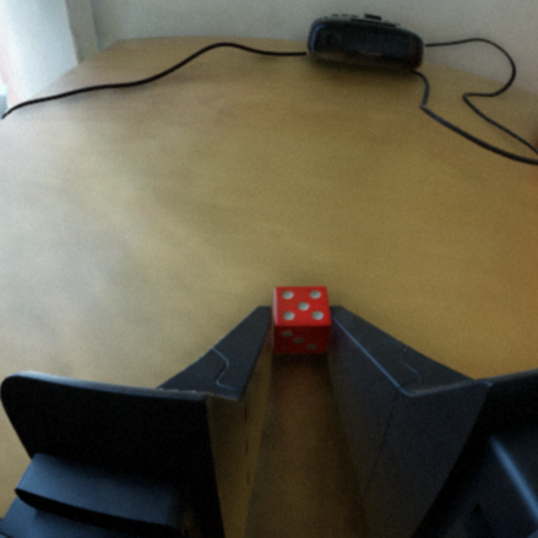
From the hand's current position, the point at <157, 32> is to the left.
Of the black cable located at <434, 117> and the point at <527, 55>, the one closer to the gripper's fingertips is the black cable located at <434, 117>.
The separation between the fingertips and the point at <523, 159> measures 14.8 cm.
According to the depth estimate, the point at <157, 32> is 37.9 cm from the camera.
